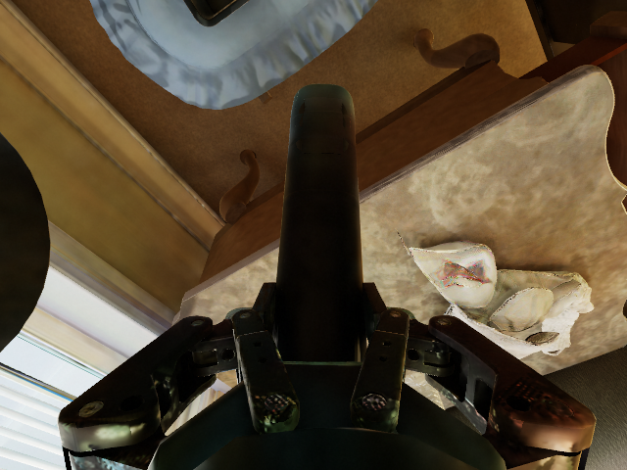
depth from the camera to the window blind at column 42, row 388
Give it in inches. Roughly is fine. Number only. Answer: 17
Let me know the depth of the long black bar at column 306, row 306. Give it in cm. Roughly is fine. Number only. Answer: 16
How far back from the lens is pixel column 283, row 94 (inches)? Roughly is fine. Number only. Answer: 33
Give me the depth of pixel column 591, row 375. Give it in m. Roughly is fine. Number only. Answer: 0.58
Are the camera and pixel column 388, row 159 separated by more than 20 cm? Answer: yep
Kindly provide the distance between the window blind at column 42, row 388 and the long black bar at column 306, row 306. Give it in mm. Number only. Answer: 472
